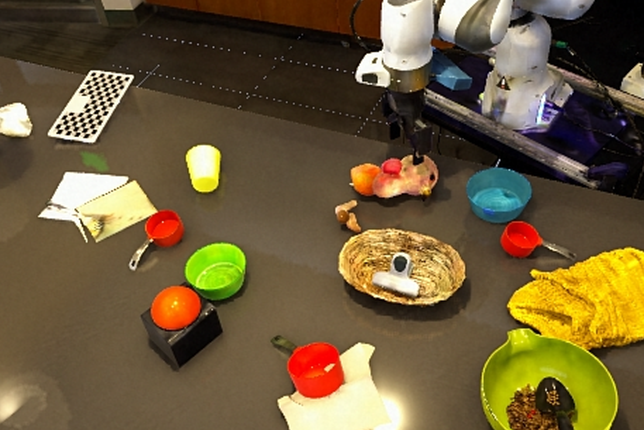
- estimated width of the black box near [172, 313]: 0.13 meters
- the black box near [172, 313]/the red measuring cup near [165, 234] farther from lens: the red measuring cup
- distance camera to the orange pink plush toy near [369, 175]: 1.42 meters
